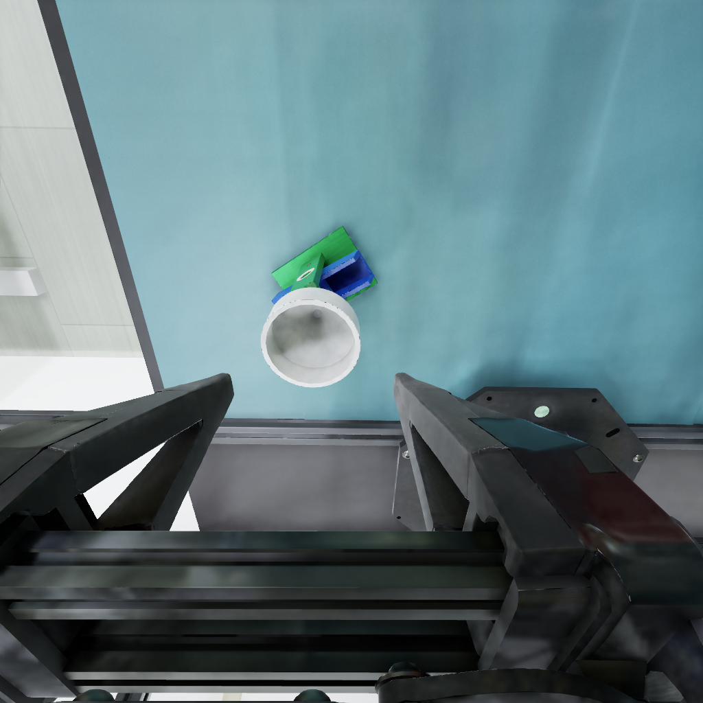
[INFO] TCP lateral offset to the spot at pixel 496,73: 4 inches to the right
[INFO] the spot at pixel 662,112 lateral side relative to the gripper: Right
[INFO] in-plane offset from the tool axis to the spot at pixel 217,25: 2 inches to the left, 6 inches up
[INFO] the toy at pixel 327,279 along-axis distance ahead of gripper: 4 inches
[INFO] gripper advance to level with the spot at pixel 496,73: 5 inches
